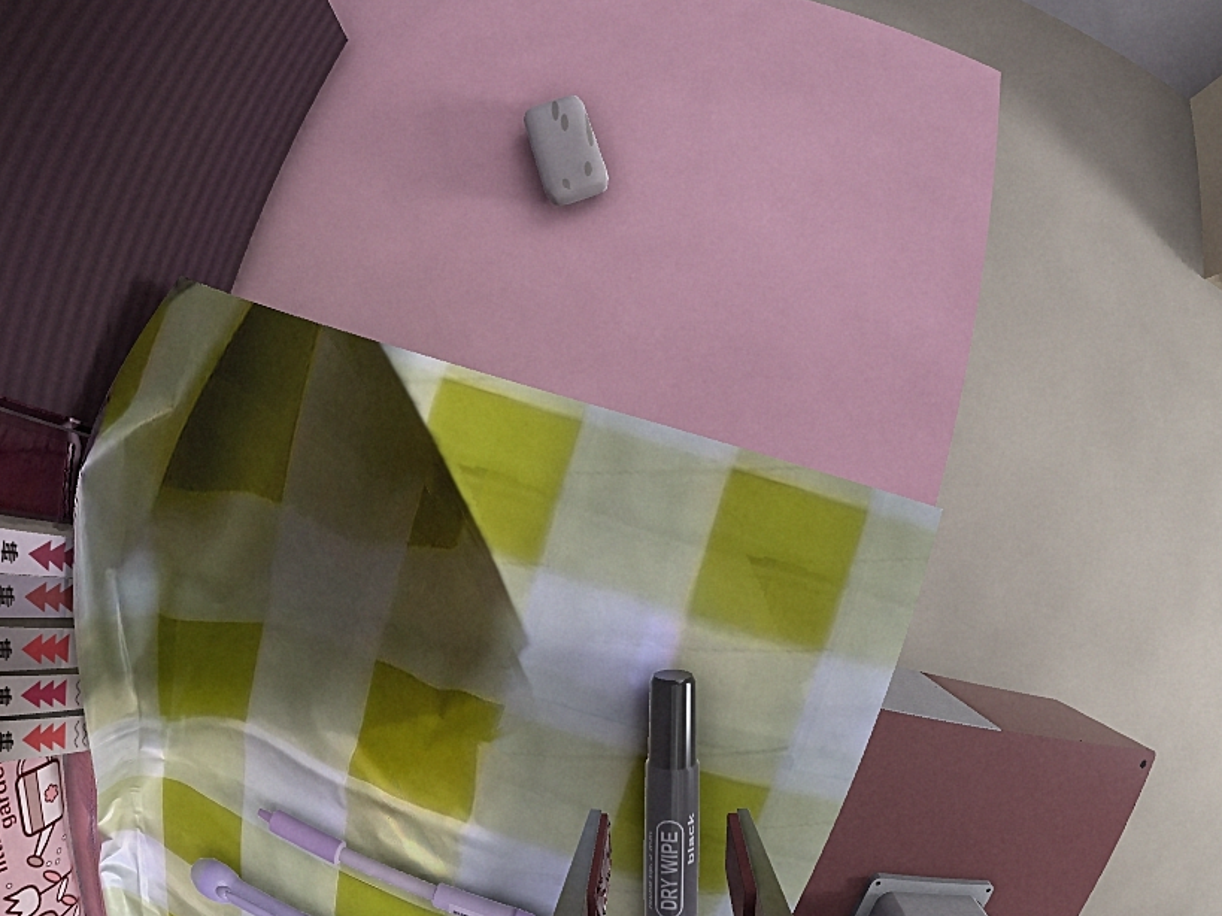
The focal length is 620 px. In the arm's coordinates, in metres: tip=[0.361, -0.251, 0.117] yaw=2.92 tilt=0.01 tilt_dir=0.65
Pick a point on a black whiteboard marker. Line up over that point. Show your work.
Black whiteboard marker: pixel (661, 897)
Going straight down, the gripper lands at: (668, 806)
Gap right in the picture ≈ -0.003 m
Gap up in the picture ≈ -0.041 m
Picture right, in the arm's axes = (cos(yaw), sin(yaw)) = (cos(2.92), sin(2.92)) = (-0.976, 0.220)
Picture up, in the arm's axes = (-sin(yaw), cos(yaw)) = (-0.220, -0.976)
Move = gap right * picture right + gap up * picture up = -0.003 * (-0.976, 0.220) + (-0.041) * (-0.220, -0.976) = (0.012, 0.039) m
New position = tip + move = (0.361, -0.251) + (0.012, 0.039) = (0.373, -0.212) m
Length of the move = sqrt(0.012^2 + 0.039^2) = 0.041 m
Lined up to begin with (within 0.02 m)? 0.041 >= 0.02, so no
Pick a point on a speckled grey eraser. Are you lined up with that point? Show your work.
Speckled grey eraser: pixel (566, 127)
Going straight down, the gripper lands at: (668, 806)
Gap right in the picture ≈ -0.038 m
Gap up in the picture ≈ 0.240 m
Picture right, in the arm's axes = (cos(yaw), sin(yaw)) = (cos(2.92), sin(2.92)) = (-0.976, 0.220)
Picture up, in the arm's axes = (-sin(yaw), cos(yaw)) = (-0.220, -0.976)
Move = gap right * picture right + gap up * picture up = -0.038 * (-0.976, 0.220) + 0.240 * (-0.220, -0.976) = (-0.016, -0.243) m
New position = tip + move = (0.361, -0.251) + (-0.016, -0.243) = (0.345, -0.494) m
Length of the move = sqrt((-0.016)^2 + (-0.243)^2) = 0.244 m
Lined up (within 0.02 m)? 0.244 >= 0.02, so no
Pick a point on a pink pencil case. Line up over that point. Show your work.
Pink pencil case: pixel (36, 789)
Going straight down, the gripper lands at: (668, 806)
Gap right in the picture ≈ -0.331 m
Gap up in the picture ≈ -0.055 m, after correcting for the viewing angle (in raw pixels, the point is above the landing spot)
Picture right, in the arm's axes = (cos(yaw), sin(yaw)) = (cos(2.92), sin(2.92)) = (-0.976, 0.220)
Picture up, in the arm's axes = (-sin(yaw), cos(yaw)) = (-0.220, -0.976)
Move = gap right * picture right + gap up * picture up = -0.331 * (-0.976, 0.220) + (-0.055) * (-0.220, -0.976) = (0.335, -0.019) m
New position = tip + move = (0.361, -0.251) + (0.335, -0.019) = (0.696, -0.270) m
Length of the move = sqrt(0.335^2 + (-0.019)^2) = 0.336 m
Lined up to begin with (within 0.02 m)? 0.336 >= 0.02, so no
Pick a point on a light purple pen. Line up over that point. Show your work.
Light purple pen: pixel (337, 849)
Going straight down, the gripper lands at: (668, 806)
Gap right in the picture ≈ -0.136 m
Gap up in the picture ≈ -0.043 m
Picture right, in the arm's axes = (cos(yaw), sin(yaw)) = (cos(2.92), sin(2.92)) = (-0.976, 0.220)
Picture up, in the arm's axes = (-sin(yaw), cos(yaw)) = (-0.220, -0.976)
Move = gap right * picture right + gap up * picture up = -0.136 * (-0.976, 0.220) + (-0.043) * (-0.220, -0.976) = (0.142, 0.012) m
New position = tip + move = (0.361, -0.251) + (0.142, 0.012) = (0.503, -0.239) m
Length of the move = sqrt(0.142^2 + 0.012^2) = 0.143 m
Lined up to begin with (within 0.02 m)? 0.143 >= 0.02, so no
